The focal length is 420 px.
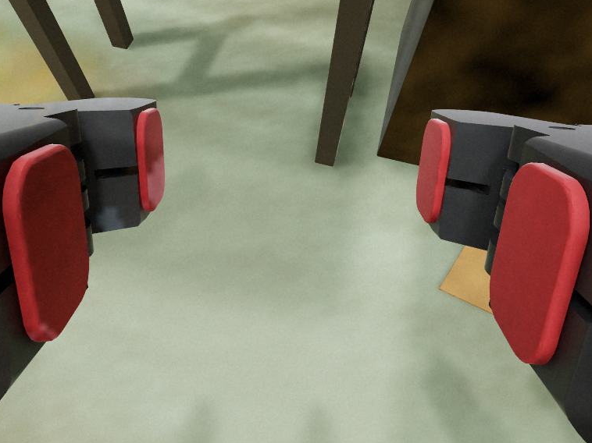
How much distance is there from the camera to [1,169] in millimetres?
61

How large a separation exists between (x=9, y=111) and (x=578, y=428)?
0.423ft

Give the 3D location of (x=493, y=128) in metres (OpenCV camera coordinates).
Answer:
(0.056, -0.027, 0.121)

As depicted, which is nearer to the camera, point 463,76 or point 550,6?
point 550,6

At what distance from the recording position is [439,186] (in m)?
0.135

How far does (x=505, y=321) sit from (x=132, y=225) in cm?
10.9

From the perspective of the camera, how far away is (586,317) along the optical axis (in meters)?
0.065

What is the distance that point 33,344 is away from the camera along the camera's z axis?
72 mm

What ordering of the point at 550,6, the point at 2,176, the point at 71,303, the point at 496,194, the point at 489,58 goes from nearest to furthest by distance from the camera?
1. the point at 2,176
2. the point at 71,303
3. the point at 496,194
4. the point at 550,6
5. the point at 489,58

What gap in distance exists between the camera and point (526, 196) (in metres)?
0.080

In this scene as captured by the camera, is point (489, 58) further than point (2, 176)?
Yes

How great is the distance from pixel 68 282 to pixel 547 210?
8.9cm

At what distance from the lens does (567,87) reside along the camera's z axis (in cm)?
54.8

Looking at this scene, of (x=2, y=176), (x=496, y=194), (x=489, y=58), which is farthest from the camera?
(x=489, y=58)

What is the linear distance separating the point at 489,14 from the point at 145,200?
505 millimetres

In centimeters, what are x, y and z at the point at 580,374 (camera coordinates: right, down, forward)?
(4.2, 2.3, 6.5)

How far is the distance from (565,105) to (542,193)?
611mm

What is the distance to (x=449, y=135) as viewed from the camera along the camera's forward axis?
13.1 cm

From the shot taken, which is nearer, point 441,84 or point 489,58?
point 489,58

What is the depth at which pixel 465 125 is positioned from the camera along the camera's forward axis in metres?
0.125

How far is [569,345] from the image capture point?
0.222 feet

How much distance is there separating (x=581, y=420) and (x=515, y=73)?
0.583 metres

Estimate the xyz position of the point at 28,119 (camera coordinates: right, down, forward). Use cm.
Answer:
(-5.6, -2.1, 8.4)
